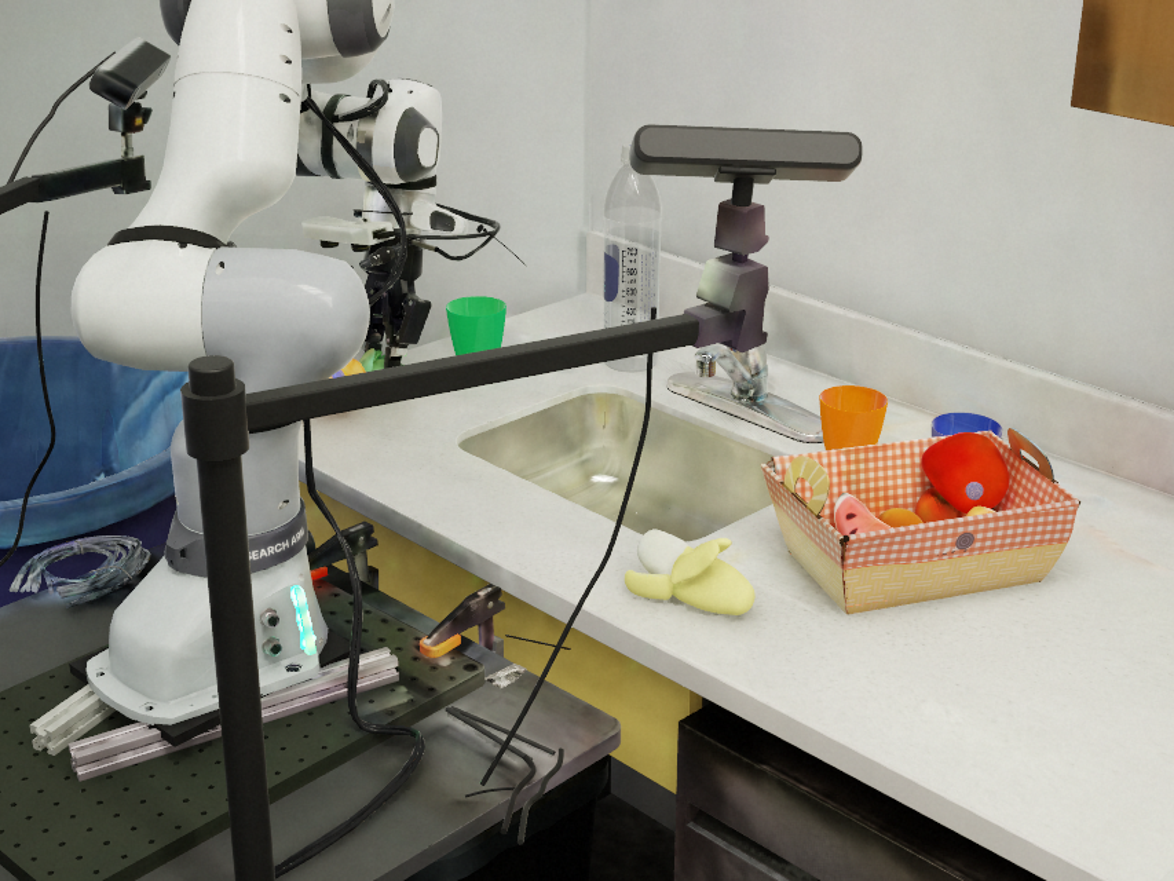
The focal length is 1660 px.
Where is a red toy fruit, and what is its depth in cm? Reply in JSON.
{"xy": [973, 460], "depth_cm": 167.8}
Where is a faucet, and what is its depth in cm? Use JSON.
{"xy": [794, 423], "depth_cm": 197.2}
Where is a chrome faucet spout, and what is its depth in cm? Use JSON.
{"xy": [735, 369], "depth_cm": 191.9}
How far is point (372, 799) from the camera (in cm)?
143.2
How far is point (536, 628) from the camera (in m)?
1.704
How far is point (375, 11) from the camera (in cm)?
152.8
